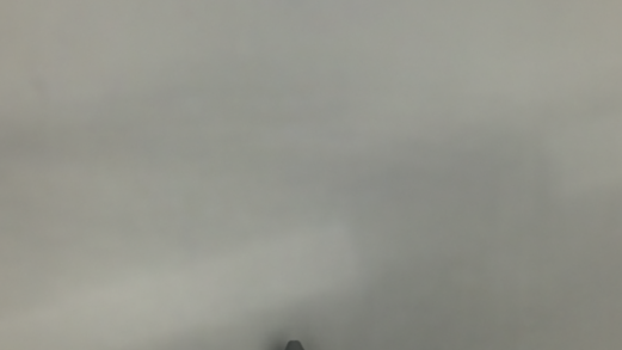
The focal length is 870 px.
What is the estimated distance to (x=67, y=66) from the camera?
195 millimetres

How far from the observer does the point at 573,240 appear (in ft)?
0.62

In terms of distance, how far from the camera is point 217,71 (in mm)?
195

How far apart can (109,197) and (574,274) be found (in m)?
0.10

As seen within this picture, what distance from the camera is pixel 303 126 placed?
19.4cm

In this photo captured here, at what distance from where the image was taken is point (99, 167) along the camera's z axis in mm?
193

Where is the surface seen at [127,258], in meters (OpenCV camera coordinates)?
(-0.040, 0.018, 0.191)

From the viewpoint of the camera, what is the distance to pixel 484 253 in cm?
19.0

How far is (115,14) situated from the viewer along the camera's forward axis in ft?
0.64

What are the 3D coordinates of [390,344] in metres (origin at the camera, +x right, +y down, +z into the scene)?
(0.017, 0.037, 0.188)

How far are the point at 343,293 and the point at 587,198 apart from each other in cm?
5.7

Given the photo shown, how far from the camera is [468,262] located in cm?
19.0

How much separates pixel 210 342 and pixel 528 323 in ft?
0.23

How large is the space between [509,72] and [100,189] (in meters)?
0.09

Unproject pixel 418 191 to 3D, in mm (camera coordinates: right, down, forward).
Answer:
(24, 4, 192)

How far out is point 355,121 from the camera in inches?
7.62

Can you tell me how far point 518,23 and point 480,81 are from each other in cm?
1.6
